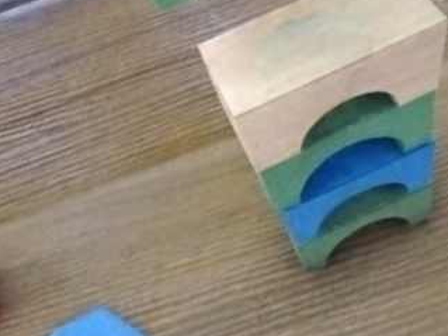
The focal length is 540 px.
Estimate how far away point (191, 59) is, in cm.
31.8
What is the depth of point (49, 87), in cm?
32.8
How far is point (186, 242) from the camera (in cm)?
25.6
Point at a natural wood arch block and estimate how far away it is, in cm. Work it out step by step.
Position in the image: (313, 63)
Opposite edges: (224, 110), (439, 10)
Apparent size = √((439 − 224)² + (110 − 10)²) = 237 px
True size ≈ 6.2 cm
Depth = focal length × true size / apparent size = 540 × 6.2 / 237 = 14.1 cm
